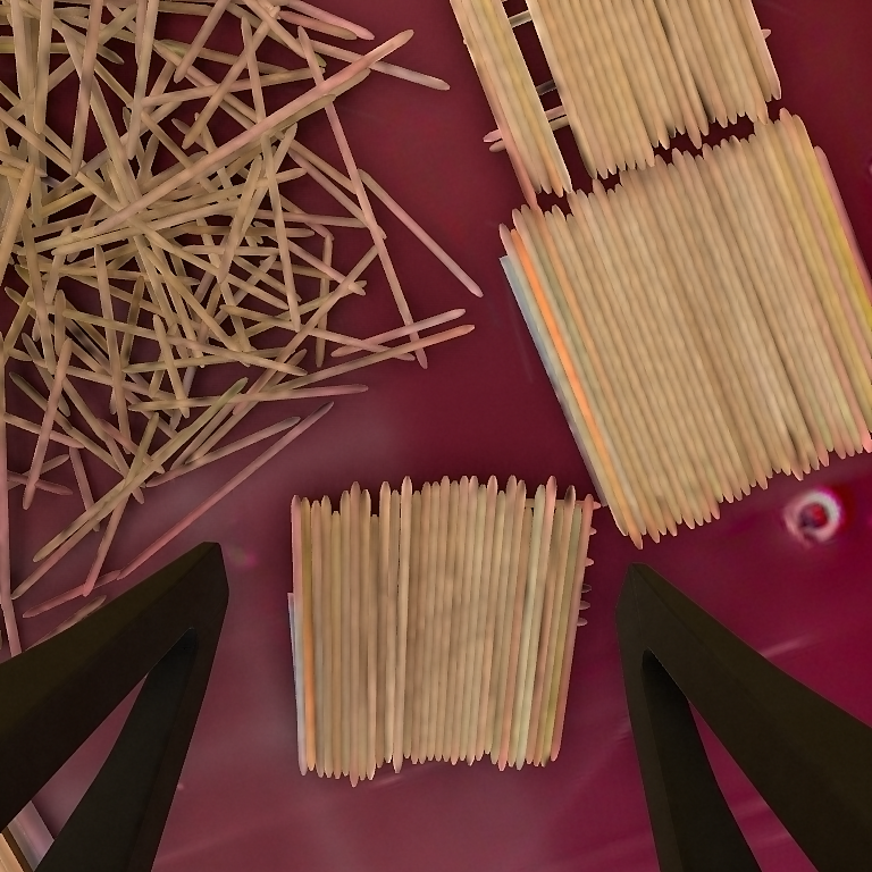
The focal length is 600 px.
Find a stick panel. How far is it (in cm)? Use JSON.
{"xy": [471, 647], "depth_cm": 12.4}
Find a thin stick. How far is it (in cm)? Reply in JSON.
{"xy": [170, 534], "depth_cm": 12.4}
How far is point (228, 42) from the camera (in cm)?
11.8
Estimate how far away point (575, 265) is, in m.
0.12
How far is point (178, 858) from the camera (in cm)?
13.3
